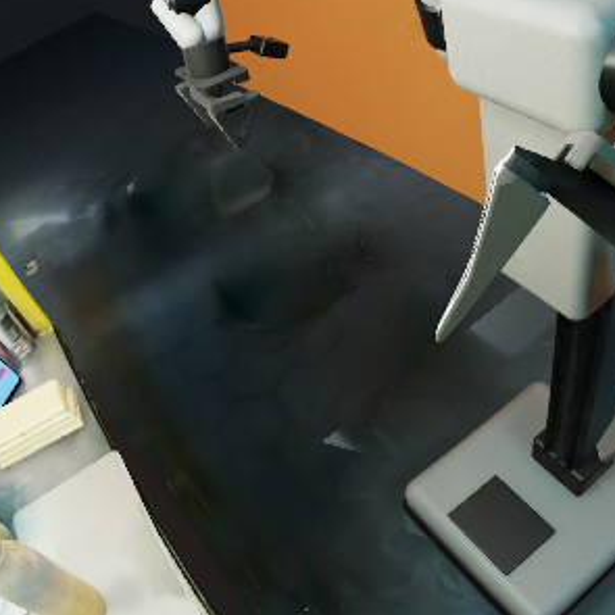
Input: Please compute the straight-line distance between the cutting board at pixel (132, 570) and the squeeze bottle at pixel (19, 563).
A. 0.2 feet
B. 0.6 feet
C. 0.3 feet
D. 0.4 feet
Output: B
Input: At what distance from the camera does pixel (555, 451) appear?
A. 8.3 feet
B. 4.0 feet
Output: B
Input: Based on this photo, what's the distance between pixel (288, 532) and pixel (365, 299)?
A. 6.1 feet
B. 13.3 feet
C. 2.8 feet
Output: C
